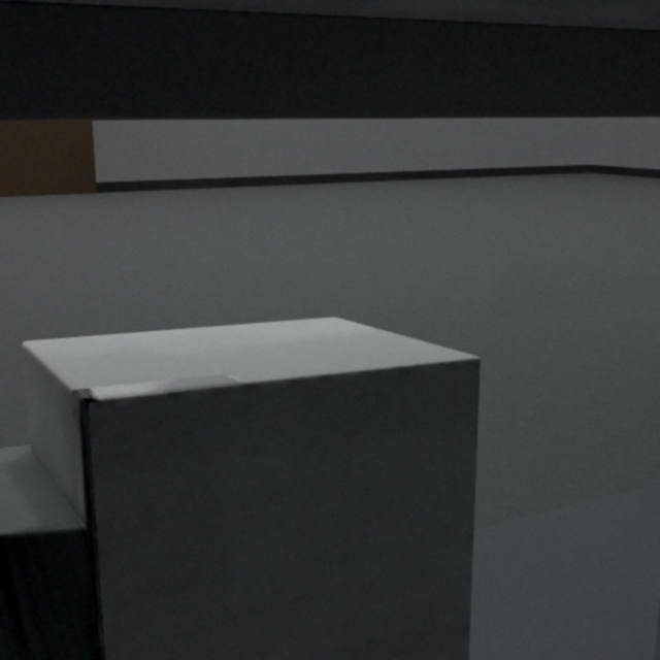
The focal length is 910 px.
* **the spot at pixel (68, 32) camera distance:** 14.1 in
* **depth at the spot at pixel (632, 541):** 57.3 in
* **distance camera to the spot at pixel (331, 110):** 16.2 in
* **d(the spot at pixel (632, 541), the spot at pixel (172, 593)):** 43.3 in
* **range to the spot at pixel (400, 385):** 22.2 in
